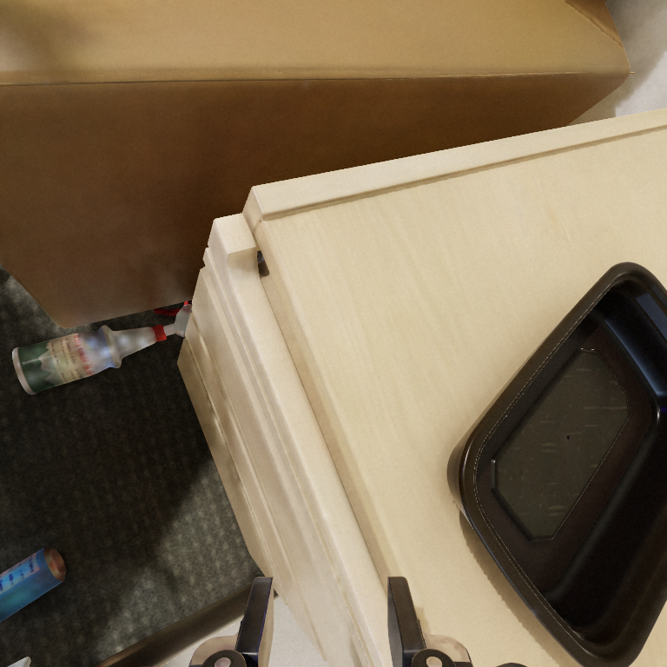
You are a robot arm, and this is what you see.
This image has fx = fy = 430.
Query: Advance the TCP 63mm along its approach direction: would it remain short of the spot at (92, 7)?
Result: Yes
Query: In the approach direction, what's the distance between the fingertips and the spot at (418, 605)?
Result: Roughly 69mm
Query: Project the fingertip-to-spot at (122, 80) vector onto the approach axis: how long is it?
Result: Roughly 111mm
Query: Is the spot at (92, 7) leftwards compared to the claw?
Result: Yes
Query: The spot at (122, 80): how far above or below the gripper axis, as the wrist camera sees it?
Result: 251mm up
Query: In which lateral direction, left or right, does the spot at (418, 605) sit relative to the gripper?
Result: Right
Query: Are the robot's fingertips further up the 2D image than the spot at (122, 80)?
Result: No
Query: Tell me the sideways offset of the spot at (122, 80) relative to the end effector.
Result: 129mm to the left
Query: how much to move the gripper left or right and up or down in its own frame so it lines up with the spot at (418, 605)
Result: 46mm to the right, then 49mm down
